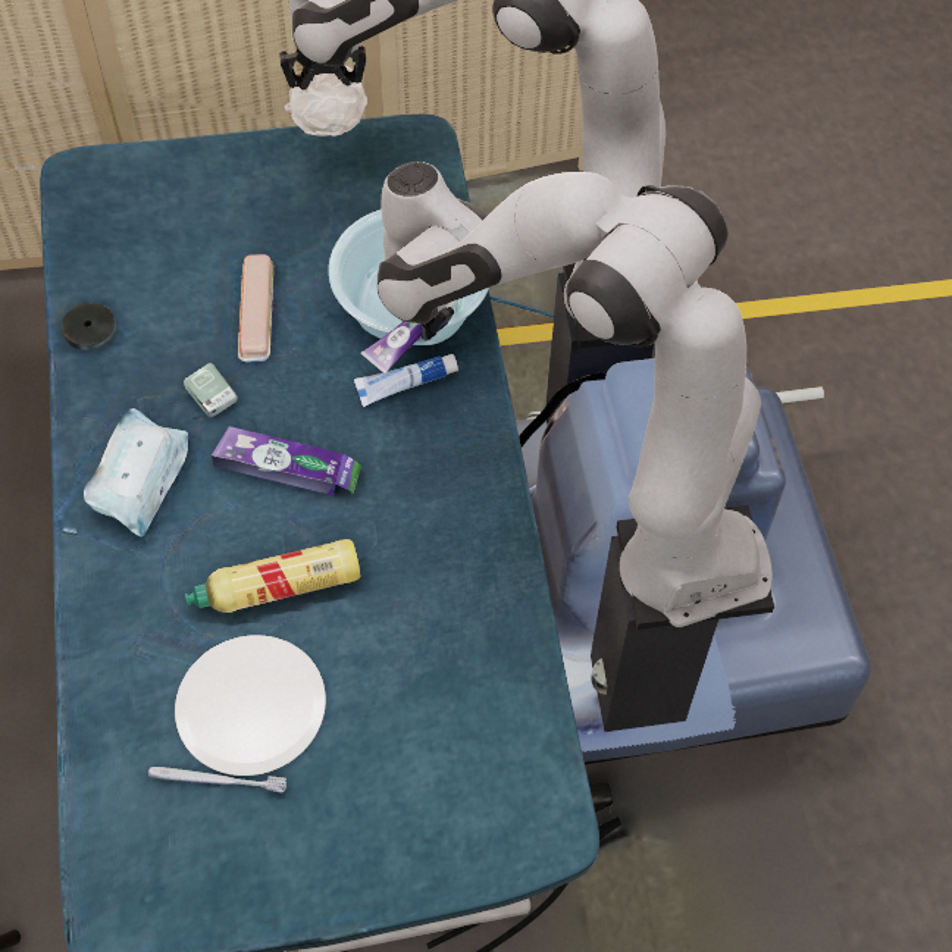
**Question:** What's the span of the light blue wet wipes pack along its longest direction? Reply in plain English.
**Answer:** 0.15 meters.

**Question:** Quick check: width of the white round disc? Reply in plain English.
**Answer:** Just about 0.20 meters.

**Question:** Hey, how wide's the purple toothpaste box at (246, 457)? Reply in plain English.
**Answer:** 0.07 meters, roughly.

